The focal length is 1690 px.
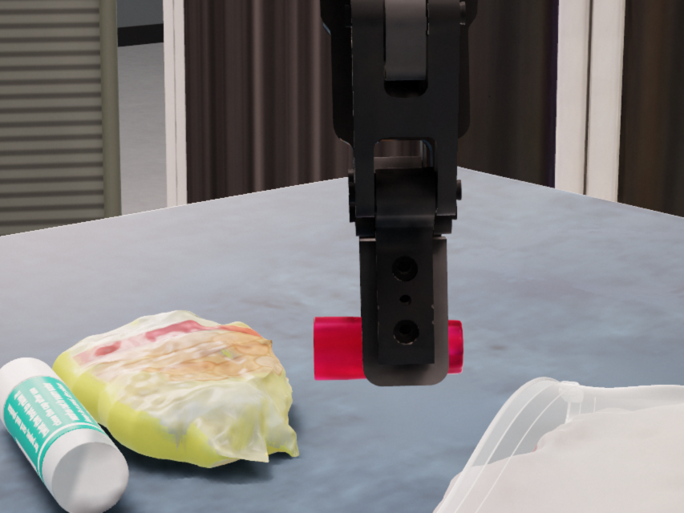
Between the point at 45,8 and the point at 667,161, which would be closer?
the point at 667,161

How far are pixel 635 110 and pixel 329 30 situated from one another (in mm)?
738

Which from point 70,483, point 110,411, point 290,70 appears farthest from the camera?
point 290,70

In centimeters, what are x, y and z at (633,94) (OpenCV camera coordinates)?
(19.4, -10.8, 112.7)

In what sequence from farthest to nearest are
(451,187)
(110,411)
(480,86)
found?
(480,86), (110,411), (451,187)

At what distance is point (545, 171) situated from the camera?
117.0 centimetres

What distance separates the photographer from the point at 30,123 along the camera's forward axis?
5.461ft

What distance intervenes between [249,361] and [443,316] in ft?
0.666

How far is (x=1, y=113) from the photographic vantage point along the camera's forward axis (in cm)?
165.9

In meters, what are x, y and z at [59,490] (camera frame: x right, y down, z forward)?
(-0.091, 0.075, 0.542)

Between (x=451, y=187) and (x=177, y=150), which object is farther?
(x=177, y=150)

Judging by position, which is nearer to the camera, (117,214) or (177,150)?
(177,150)

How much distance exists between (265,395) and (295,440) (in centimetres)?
2.0

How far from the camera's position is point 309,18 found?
4.489ft

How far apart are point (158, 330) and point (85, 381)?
0.040m

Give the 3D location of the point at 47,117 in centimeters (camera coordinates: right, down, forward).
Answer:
(-29.1, -13.7, 166.8)

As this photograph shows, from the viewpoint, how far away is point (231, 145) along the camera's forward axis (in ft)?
4.898

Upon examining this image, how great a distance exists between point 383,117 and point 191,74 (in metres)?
1.158

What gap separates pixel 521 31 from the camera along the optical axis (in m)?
1.167

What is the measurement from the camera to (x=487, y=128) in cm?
121.1

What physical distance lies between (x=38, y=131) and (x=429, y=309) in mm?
1291

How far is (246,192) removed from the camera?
1.483m

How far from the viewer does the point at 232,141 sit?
1490 mm
